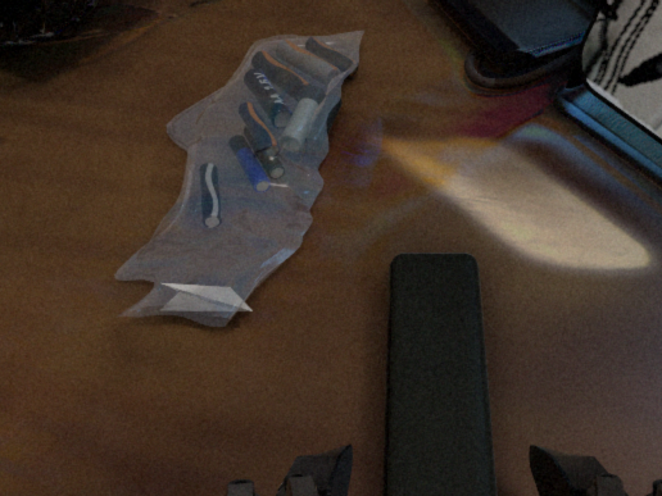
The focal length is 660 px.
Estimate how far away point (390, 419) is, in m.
0.274
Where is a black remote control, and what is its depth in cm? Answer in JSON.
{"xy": [448, 314], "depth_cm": 30.5}
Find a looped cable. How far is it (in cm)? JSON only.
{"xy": [471, 74], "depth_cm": 44.1}
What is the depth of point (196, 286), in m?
0.318
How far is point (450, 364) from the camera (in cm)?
28.9
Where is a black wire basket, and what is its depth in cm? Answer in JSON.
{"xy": [87, 10], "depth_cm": 49.8}
